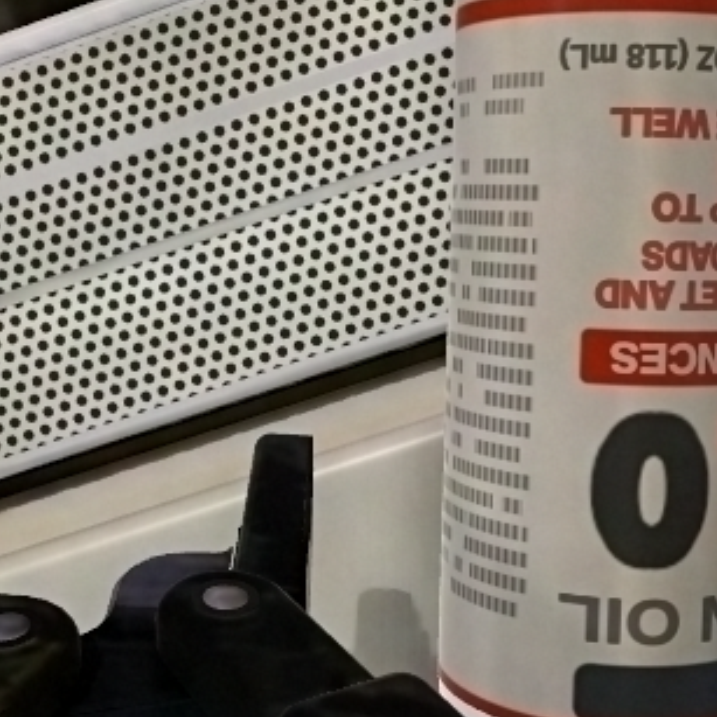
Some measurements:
A straight line from the white bottle seen at x=615, y=216 to the spot at pixel x=10, y=166 would be 246 millimetres long.
A straight line from the spot at pixel x=400, y=166 to the spot at pixel x=82, y=613 would be 189 millimetres long.
A straight line from the spot at pixel x=15, y=407 to the spot at pixel x=372, y=3 would be 150 millimetres long.
A straight line from the spot at pixel x=202, y=213 to the spot at pixel x=589, y=367 would be 223 millimetres long.
